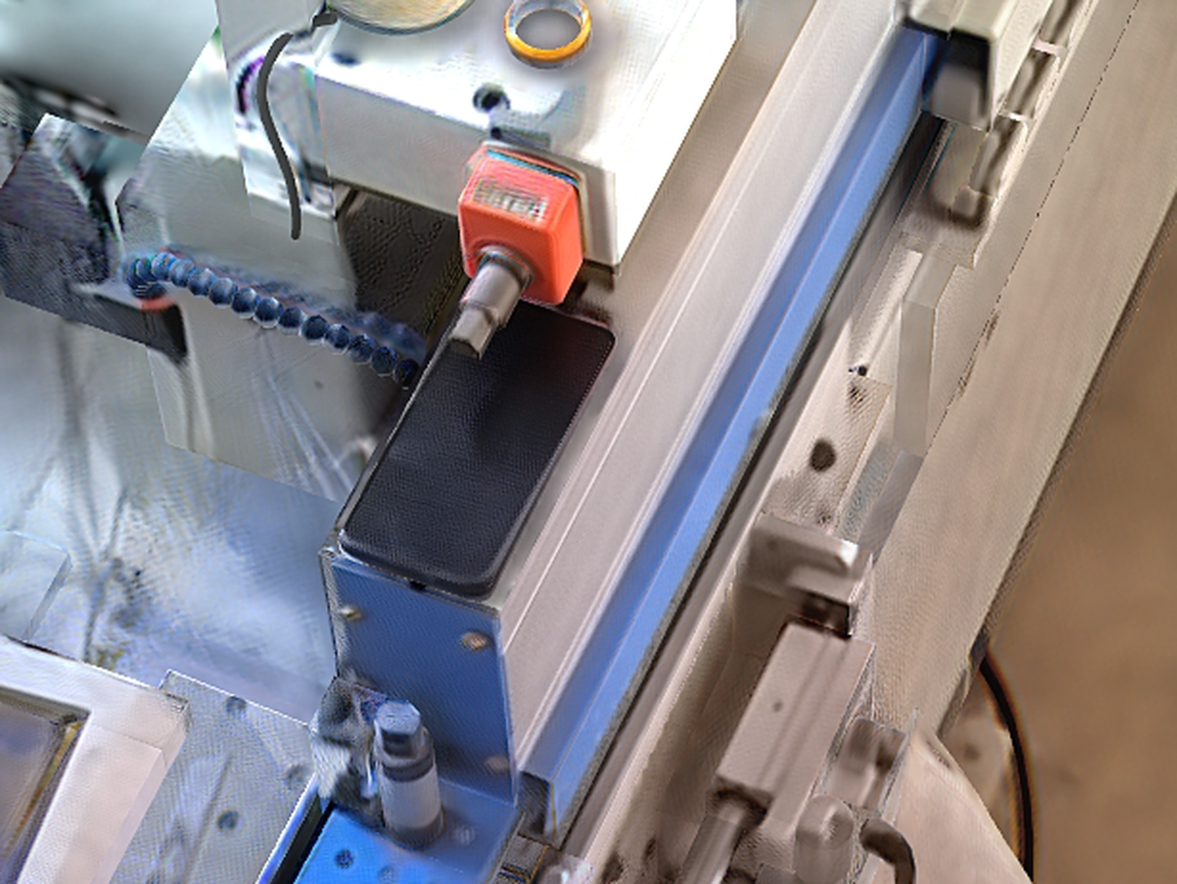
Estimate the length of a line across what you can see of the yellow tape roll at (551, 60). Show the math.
Actual size ≈ 3.8 cm
Opposite edges: (506, 34), (592, 34)
Size in pixels = 592 - 506 = 86 px
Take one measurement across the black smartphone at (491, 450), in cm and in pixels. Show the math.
Actual size ≈ 7.5 cm
Opposite edges: (406, 407), (551, 480)
Size in pixels = √((551 - 406)² + (480 - 407)²) = 162 px
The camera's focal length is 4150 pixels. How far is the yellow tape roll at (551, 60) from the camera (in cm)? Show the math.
Depth = focal length × actual size / size in pixels = 4150 × 3.8 / 86 = 183.4 cm
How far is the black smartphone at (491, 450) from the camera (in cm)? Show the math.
Depth = focal length × actual size / size in pixels = 4150 × 7.5 / 162 = 192.1 cm
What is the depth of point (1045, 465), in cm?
301.7
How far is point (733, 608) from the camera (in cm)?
218.7
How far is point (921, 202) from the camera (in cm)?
228.0
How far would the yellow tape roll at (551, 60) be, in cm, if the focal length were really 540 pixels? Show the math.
Depth = focal length × actual size / size in pixels = 540 × 3.8 / 86 = 23.9 cm
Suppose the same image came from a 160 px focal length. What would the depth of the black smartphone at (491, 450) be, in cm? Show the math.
Depth = focal length × actual size / size in pixels = 160 × 7.5 / 162 = 7.4 cm
